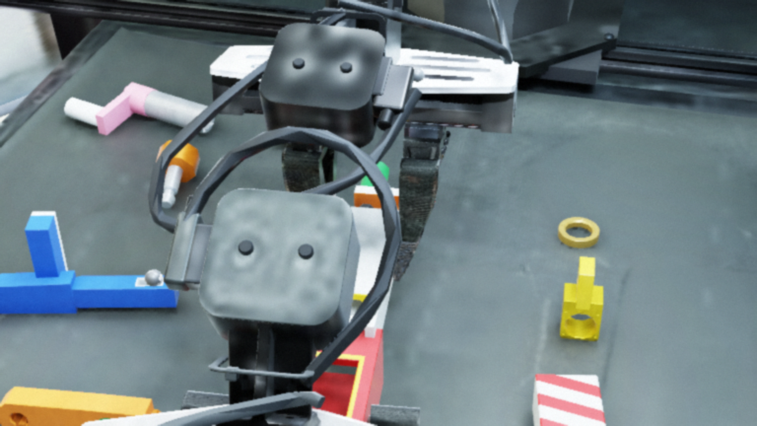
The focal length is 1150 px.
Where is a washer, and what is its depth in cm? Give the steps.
Location: (562, 231)
Opposite edges: (557, 232), (599, 232)
Size in pixels = 599 - 557 = 42 px
True size ~ 2.5 cm
Depth = focal length * true size / size in pixels = 1150 * 2.5 / 42 = 68.5 cm
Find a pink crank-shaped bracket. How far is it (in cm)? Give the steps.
Location: (114, 116)
Opposite edges: (65, 114), (191, 101)
Size in pixels = sqrt((191 - 65)**2 + (114 - 101)**2) = 127 px
True size ~ 9.2 cm
Depth = focal length * true size / size in pixels = 1150 * 9.2 / 127 = 83.3 cm
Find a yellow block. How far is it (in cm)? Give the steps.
Location: (576, 297)
Opposite edges: (562, 296), (603, 300)
Size in pixels = sqrt((603 - 562)**2 + (300 - 296)**2) = 41 px
True size ~ 2.1 cm
Depth = focal length * true size / size in pixels = 1150 * 2.1 / 41 = 58.9 cm
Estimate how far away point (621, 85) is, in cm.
86.0
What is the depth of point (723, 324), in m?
0.640
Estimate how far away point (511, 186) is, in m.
0.751
